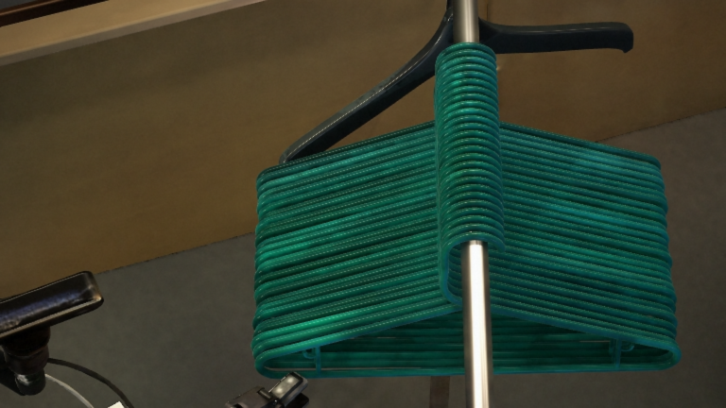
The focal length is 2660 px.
viewer distance to the surface at 419,200 - 264 cm
viewer distance to the surface at 491,215 - 248 cm
viewer distance to the metal clothing rack near 475,255 - 245 cm
viewer distance to the green hanger near 262,369 - 263 cm
viewer distance to the surface at 421,233 - 261 cm
viewer distance to the surface at 432,143 - 268 cm
the surface at 339,180 distance from viewpoint - 270 cm
the surface at 433,157 distance from viewpoint - 267 cm
